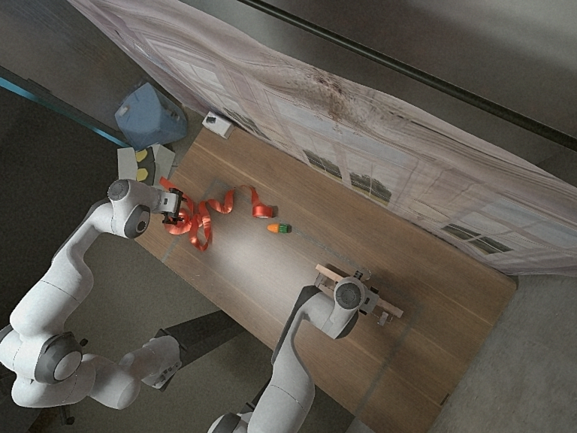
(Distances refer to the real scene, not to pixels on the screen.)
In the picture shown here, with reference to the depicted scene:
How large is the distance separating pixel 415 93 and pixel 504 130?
481 millimetres

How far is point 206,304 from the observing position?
2.238m

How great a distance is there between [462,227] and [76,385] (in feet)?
3.913

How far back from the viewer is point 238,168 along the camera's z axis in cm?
138.5

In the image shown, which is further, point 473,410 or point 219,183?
point 219,183

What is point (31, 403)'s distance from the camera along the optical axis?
729mm

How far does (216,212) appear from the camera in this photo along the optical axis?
1.376m

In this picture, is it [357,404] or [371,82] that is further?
[371,82]

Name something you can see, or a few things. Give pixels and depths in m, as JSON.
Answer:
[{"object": "red orange ribbon", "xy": [194, 227], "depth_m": 1.370}, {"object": "blue bin", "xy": [151, 109], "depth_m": 2.182}, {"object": "white box", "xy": [225, 131], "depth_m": 1.377}, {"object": "wooden hanger", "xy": [396, 310], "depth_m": 1.074}]

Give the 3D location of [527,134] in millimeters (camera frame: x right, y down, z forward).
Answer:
(1164, -397, 1436)

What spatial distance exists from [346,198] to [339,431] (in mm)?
1594

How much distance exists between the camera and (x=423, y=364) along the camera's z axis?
1086 millimetres

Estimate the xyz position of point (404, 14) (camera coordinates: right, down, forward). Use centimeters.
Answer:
(47.6, -82.8, 121.1)

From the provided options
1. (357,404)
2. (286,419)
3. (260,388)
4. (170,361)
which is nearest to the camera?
(286,419)

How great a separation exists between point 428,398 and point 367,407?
22.3 centimetres

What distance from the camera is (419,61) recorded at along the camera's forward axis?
139.9 cm

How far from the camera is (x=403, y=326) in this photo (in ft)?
3.679

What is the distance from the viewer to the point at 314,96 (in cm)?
61.3
